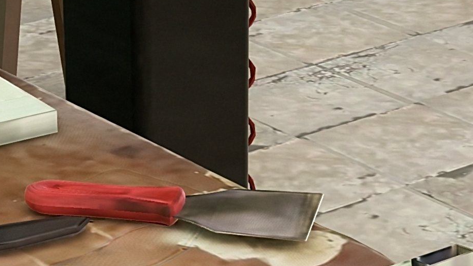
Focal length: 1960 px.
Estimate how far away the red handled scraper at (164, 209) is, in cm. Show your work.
Real span ≈ 20.3 cm
Endpoints: (26, 202), (315, 217)
Apparent span = √((315 − 26)² + (217 − 202)²) = 289 px
Depth = focal length × real span ÷ apparent span = 1960 × 20.3 ÷ 289 = 137.7 cm
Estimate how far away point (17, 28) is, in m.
3.428
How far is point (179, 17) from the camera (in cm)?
210.0
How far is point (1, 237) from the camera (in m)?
1.328
